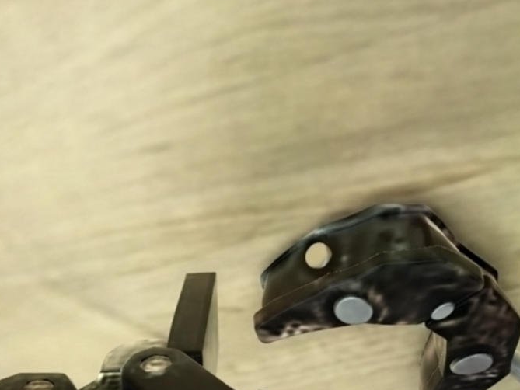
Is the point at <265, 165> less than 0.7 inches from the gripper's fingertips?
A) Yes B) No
B
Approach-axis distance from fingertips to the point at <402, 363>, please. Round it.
1 inch
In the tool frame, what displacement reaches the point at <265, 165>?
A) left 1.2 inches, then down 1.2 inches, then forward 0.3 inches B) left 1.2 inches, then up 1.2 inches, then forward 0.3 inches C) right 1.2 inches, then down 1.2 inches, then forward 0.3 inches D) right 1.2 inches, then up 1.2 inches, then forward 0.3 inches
B
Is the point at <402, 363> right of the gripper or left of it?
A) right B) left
A
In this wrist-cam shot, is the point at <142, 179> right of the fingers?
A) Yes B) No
B
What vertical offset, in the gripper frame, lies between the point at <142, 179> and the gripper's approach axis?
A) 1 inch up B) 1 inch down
A
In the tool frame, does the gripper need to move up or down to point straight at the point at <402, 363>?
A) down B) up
A
